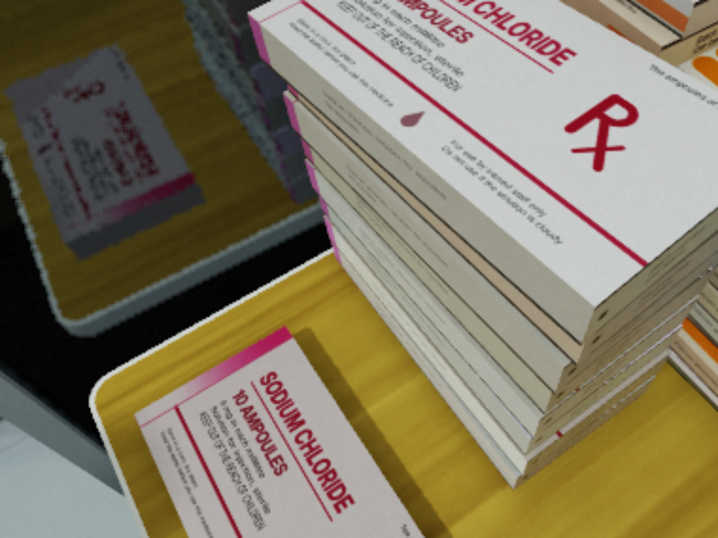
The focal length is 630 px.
Depth-wise, which is further back, the point at <273, 148> or the stacked box seen at <327, 144>?
The point at <273, 148>
What's the straight distance from the point at <660, 167> over to the point at <273, 148>?
Approximately 0.262m
What depth would a depth sensor at the camera report for the point at <265, 240>?
Approximately 0.479m
